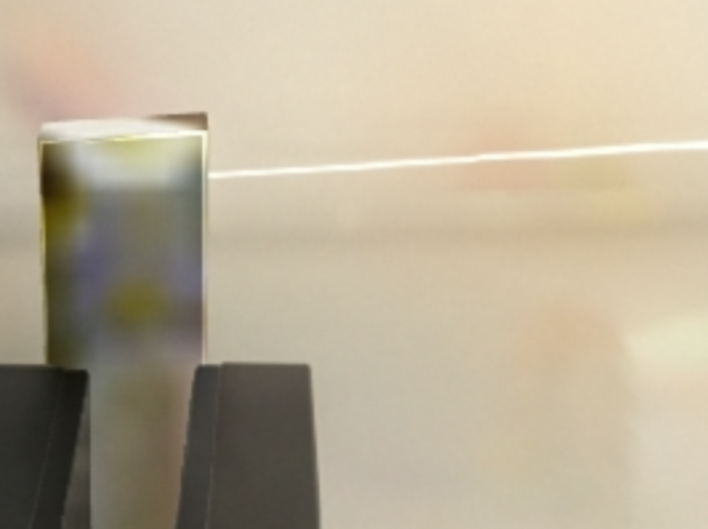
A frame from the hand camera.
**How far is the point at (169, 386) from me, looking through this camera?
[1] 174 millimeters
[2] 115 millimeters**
[2] 115 millimeters

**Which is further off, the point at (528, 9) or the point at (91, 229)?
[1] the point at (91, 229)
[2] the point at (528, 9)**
[2] the point at (528, 9)

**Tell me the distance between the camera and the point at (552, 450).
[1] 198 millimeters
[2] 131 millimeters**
[1] 198 millimeters

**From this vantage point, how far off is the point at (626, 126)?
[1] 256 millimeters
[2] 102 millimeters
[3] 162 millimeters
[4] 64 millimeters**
[1] 256 millimeters

